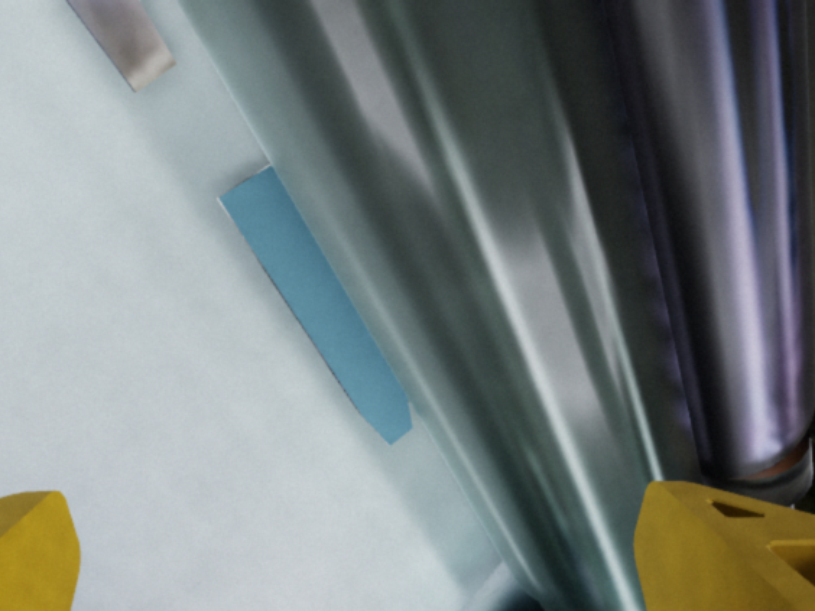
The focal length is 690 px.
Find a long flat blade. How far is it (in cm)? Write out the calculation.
Location: (122, 46)
Endpoints: (101, 47), (147, 13)
Size in the image = √((147 − 101)² + (47 − 13)²) = 57 px
Actual size ≈ 1.3 cm
Depth = focal length × actual size ÷ size in the image = 690 × 1.3 ÷ 57 = 15.7 cm
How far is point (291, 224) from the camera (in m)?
0.188
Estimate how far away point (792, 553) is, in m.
0.077
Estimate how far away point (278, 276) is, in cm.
19.0
